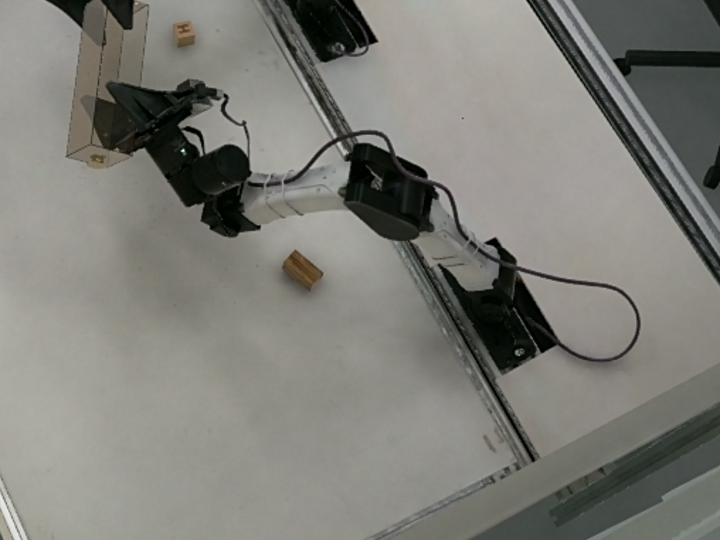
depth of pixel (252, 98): 201cm
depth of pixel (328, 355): 186cm
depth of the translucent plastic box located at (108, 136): 158cm
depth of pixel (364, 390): 185cm
